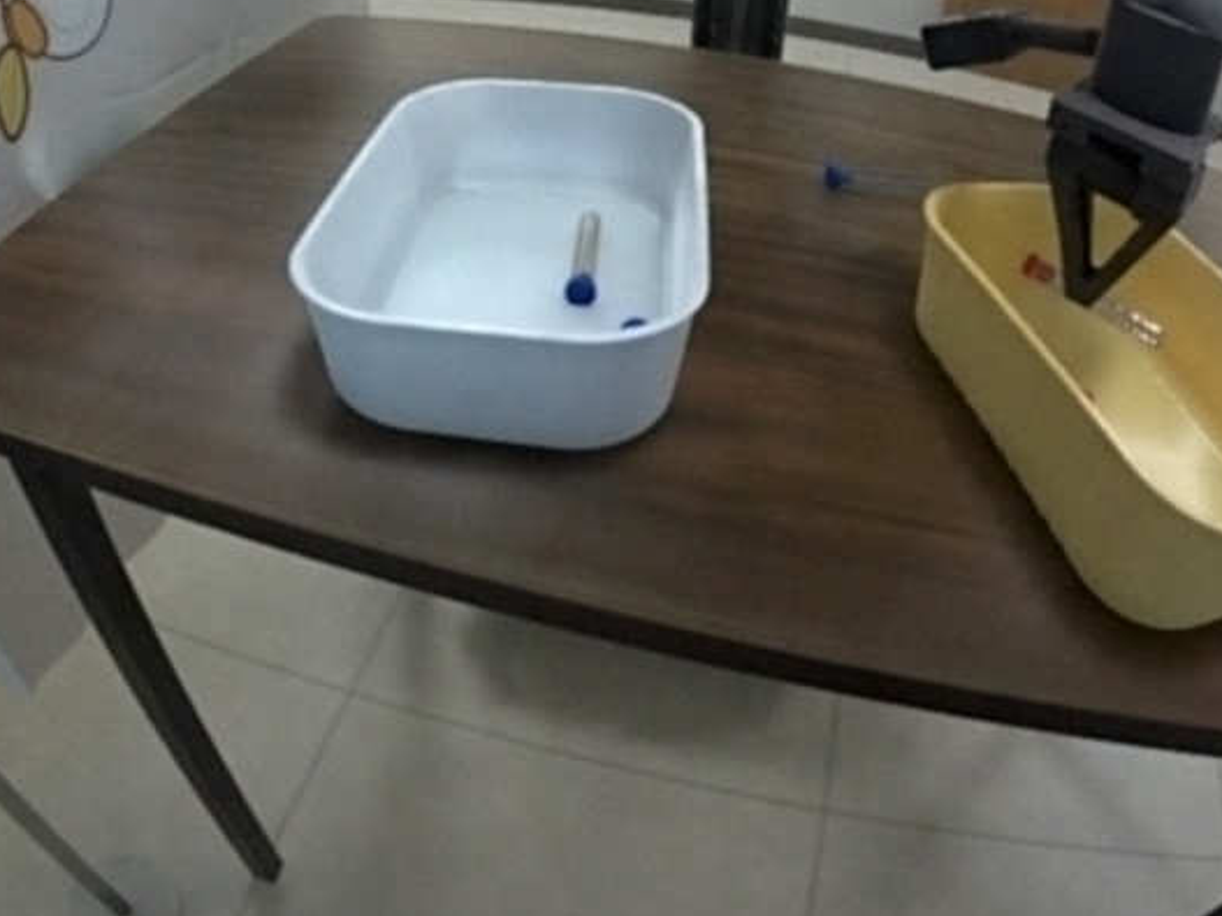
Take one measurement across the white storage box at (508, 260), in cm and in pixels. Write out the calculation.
Actual size ≈ 16.3 cm
Endpoints: (299, 243), (709, 277)
Size in pixels = √((709 - 299)² + (277 - 243)²) = 411 px
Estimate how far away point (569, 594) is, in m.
0.302
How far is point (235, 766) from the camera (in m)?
1.003
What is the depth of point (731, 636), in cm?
28.9
